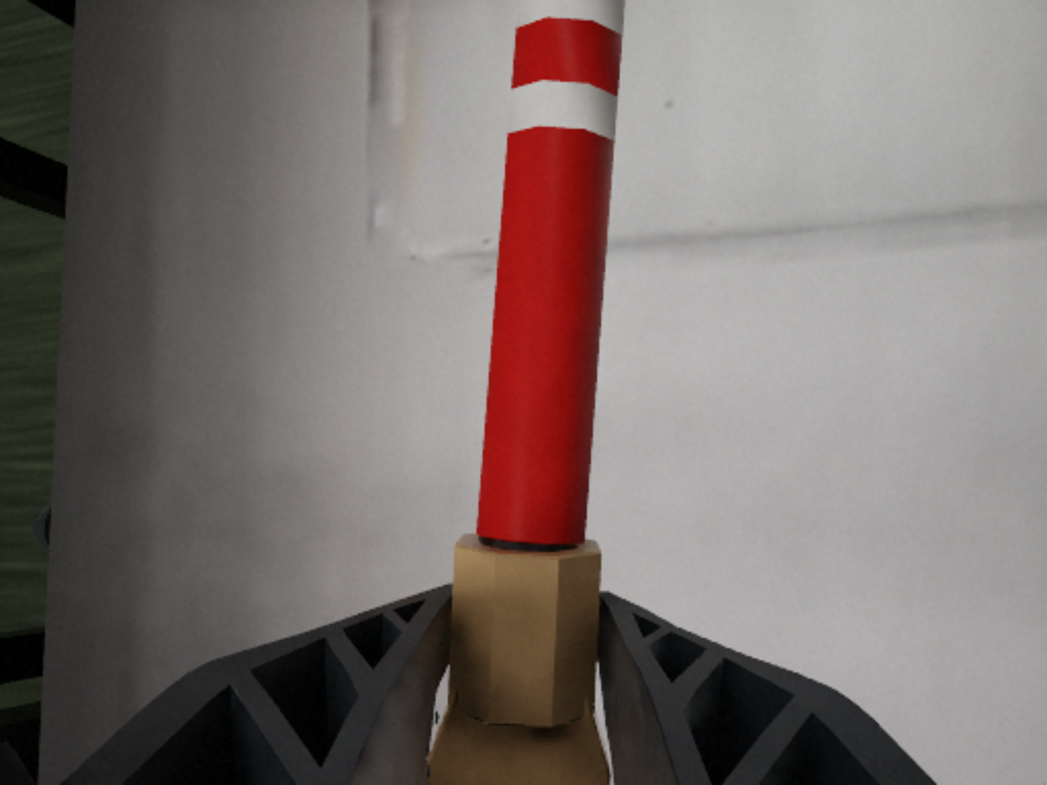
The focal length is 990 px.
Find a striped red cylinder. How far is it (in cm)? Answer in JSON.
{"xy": [544, 469], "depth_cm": 10.5}
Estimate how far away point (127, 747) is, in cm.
6.7
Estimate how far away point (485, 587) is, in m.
0.103
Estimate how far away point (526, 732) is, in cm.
10.6
